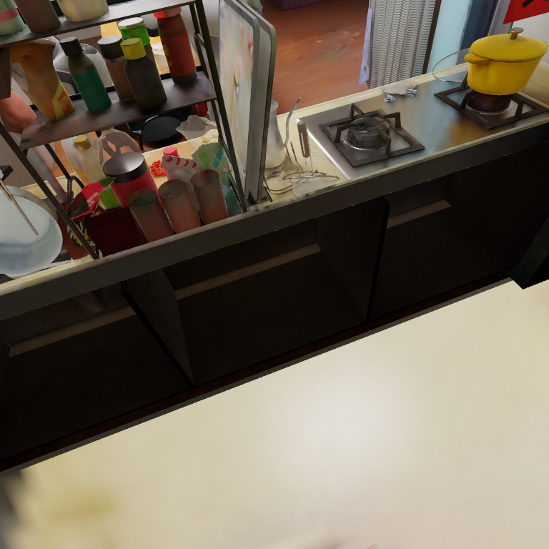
Input: How far from the reddish-brown jar at (208, 204) is pixel (56, 364)?
Output: about 122.9 cm
Input: Is the yellow pot lid at (507, 53) nearer the camera than the black metal spice rack at (106, 118) is? Answer yes or no.
Output: no
Input: Which is closest to the camera between the light grey dish cloth at (400, 88) and the dark bottle at (147, 83)?
Output: the dark bottle
Input: Between the reddish-brown jar at (208, 204) and the pan support at (347, 155), which is at greater depth?
Output: the pan support
Input: Checking: how far is pixel (470, 161) from my camera right now?
Output: about 103.7 cm
Input: Distance from camera: which is greater, pixel (194, 383) or pixel (258, 282)?
Output: pixel (258, 282)
Input: Checking: how far is the yellow pot lid at (507, 53) from pixel (470, 161)?
Output: about 35.7 cm
Input: Measure the straight-line distance from the black metal spice rack at (106, 118) to the dark bottle at (147, 83).
Output: about 10.9 cm
